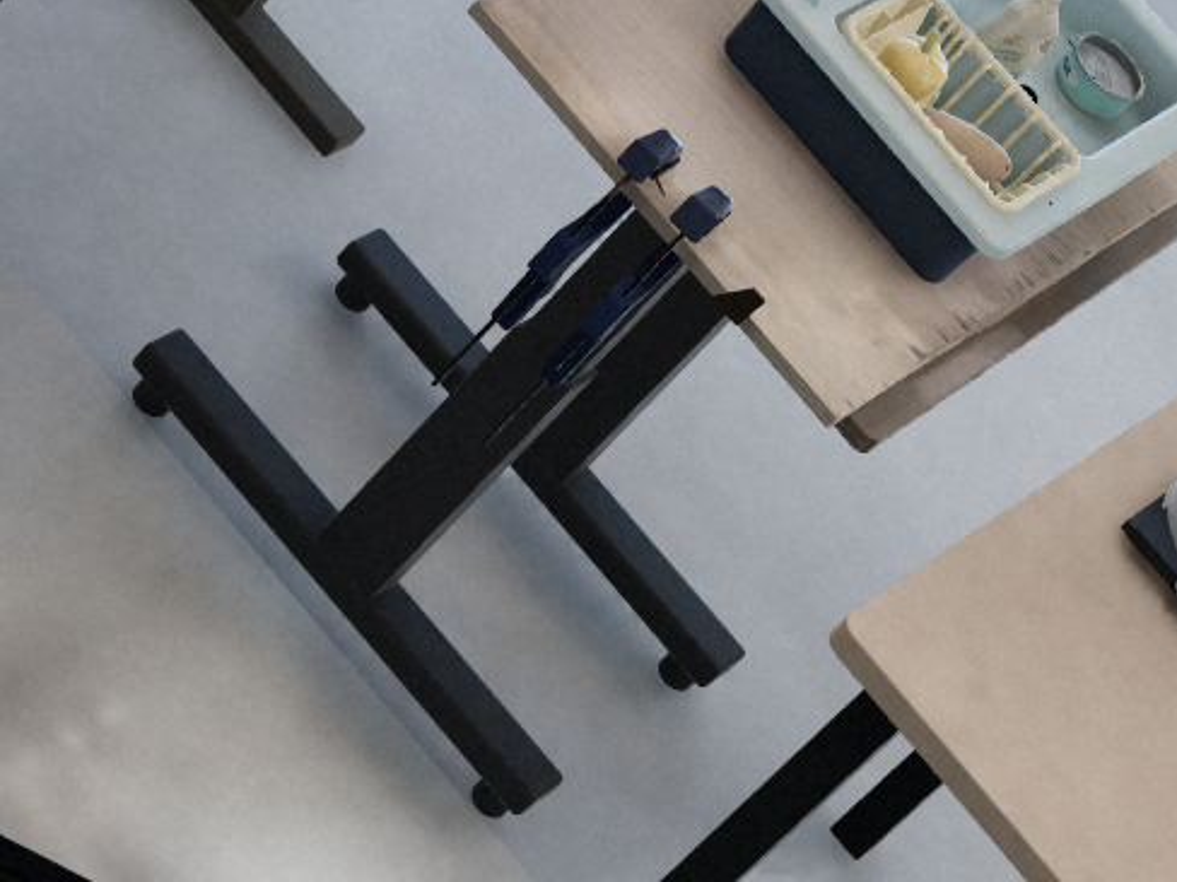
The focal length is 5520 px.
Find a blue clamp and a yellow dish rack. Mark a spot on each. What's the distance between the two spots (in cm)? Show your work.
Blue clamp: pixel (555, 372), depth ≈ 388.1 cm
Yellow dish rack: pixel (900, 6), depth ≈ 400.1 cm
Gap across the image ≈ 35.8 cm
Depth gap = 400.1 - 388.1 = 12.0 cm
Straight-line distance = sqrt(gap across the image^2 + depth gap^2) = sqrt(35.8^2 + 12.0^2) = 37.8 cm
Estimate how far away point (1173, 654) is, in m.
3.871
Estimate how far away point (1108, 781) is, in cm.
373.1
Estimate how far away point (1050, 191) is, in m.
3.955
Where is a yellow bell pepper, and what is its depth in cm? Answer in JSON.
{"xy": [912, 63], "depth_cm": 391.0}
